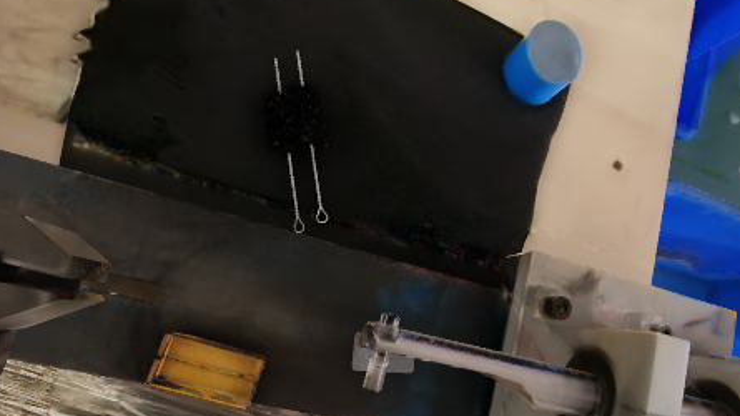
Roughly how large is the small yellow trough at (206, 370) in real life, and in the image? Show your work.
True size ~ 5.2 cm
Opposite edges: (159, 357), (257, 384)
Size in the image = sqrt((257 - 159)**2 + (384 - 357)**2) = 102 px
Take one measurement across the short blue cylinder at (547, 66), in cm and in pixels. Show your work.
True size ~ 4.9 cm
Opposite edges: (520, 39), (566, 86)
Size in the image = sqrt((566 - 520)**2 + (86 - 39)**2) = 66 px
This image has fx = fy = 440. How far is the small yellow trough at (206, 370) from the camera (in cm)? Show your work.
Depth = focal length * true size / size in the image = 440 * 5.2 / 102 = 22.4 cm
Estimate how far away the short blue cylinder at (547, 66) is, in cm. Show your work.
Depth = focal length * true size / size in the image = 440 * 4.9 / 66 = 32.7 cm
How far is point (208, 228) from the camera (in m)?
0.253
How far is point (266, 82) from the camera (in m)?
0.307
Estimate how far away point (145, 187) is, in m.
0.281
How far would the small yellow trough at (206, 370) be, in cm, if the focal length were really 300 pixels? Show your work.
Depth = focal length * true size / size in the image = 300 * 5.2 / 102 = 15.3 cm
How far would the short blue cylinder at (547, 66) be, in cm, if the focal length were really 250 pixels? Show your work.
Depth = focal length * true size / size in the image = 250 * 4.9 / 66 = 18.6 cm
